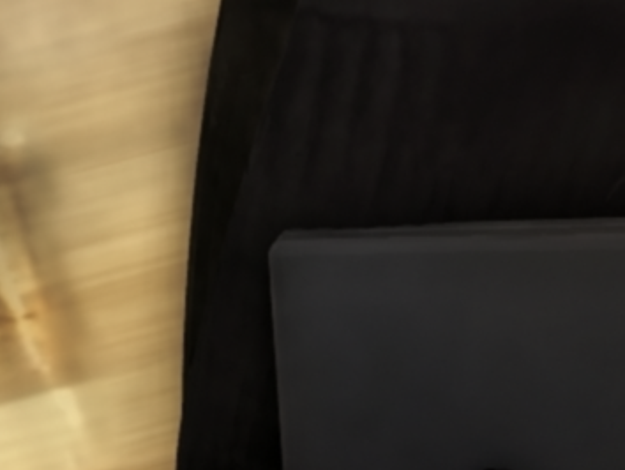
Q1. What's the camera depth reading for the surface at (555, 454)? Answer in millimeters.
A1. 149 mm

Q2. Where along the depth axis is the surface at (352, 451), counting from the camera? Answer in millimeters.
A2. 152 mm

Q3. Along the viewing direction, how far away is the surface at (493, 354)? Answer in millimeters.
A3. 143 mm

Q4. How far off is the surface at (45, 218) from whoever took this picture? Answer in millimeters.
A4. 181 mm

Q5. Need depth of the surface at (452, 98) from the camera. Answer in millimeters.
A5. 142 mm

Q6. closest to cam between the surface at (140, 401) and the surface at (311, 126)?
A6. the surface at (311, 126)

